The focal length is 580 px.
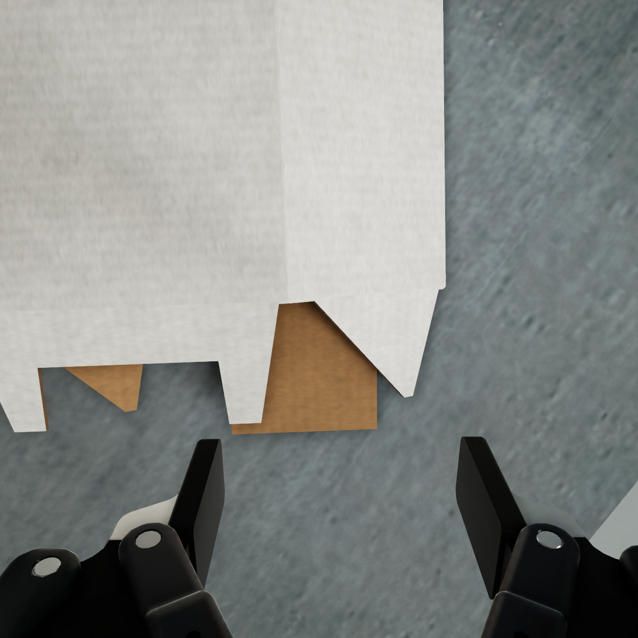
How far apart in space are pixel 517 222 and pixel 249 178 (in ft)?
0.419

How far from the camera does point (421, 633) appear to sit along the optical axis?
29.1 centimetres

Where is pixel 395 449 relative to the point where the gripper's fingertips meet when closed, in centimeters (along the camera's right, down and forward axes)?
(3.1, 2.5, 11.0)

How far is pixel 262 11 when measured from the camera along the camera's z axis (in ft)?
0.689

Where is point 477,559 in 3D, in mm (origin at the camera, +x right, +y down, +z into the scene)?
(39, 60, 143)

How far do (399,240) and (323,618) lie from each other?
7.54 inches

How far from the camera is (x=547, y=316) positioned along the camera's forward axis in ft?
0.891

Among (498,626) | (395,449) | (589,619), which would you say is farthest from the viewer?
(395,449)

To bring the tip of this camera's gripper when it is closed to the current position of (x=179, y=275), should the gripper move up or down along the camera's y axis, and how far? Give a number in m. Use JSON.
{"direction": "up", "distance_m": 0.055}

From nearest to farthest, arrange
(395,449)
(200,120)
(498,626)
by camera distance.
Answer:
(498,626)
(200,120)
(395,449)

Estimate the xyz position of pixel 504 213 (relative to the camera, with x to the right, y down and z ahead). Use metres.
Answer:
(0.085, -0.049, 0.265)

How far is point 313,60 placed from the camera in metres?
0.220

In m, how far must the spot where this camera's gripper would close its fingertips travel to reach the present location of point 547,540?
0.067

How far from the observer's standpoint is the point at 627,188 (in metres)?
0.264

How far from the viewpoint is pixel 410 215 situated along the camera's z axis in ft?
0.822

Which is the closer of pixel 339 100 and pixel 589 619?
pixel 589 619

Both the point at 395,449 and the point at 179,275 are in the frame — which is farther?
the point at 395,449

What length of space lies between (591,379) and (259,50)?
0.208 meters

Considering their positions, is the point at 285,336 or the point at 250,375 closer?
the point at 250,375

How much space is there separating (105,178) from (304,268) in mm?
82

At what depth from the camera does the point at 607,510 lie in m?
0.284

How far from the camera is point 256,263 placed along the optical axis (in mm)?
221

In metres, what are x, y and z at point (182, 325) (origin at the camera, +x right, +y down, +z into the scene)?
(-0.053, 0.003, 0.226)

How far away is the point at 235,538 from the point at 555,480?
159 millimetres

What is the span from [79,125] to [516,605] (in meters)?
0.207

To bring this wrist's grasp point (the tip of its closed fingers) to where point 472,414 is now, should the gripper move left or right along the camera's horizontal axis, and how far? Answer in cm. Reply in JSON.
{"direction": "right", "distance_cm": 6.8}

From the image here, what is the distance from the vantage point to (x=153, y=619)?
94 mm
